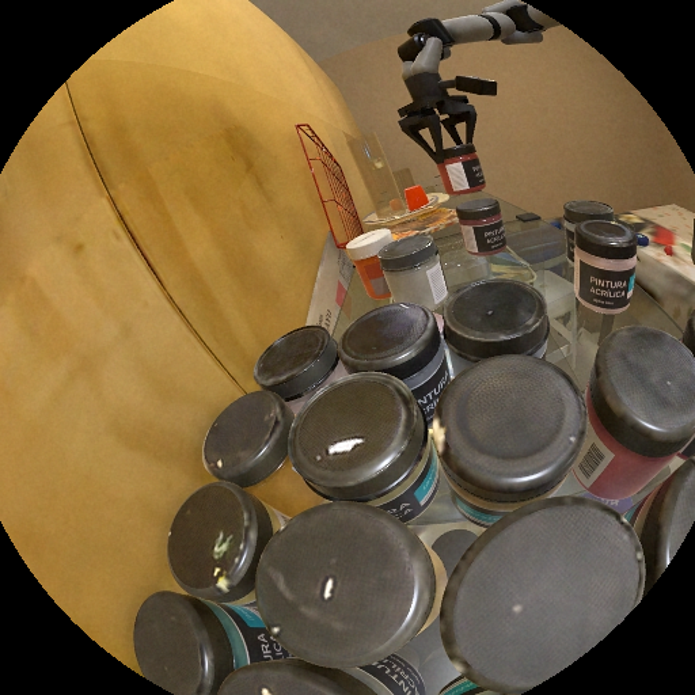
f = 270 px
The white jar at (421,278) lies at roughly 268 mm from the camera.
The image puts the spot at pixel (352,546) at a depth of 75 mm.
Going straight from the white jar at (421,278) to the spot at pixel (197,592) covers 306 mm.
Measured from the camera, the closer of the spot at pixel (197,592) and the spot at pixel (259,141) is the spot at pixel (197,592).
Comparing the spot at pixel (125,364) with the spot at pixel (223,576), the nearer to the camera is the spot at pixel (223,576).
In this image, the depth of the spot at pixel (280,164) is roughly 354 mm.
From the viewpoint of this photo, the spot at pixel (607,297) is 159 mm away.
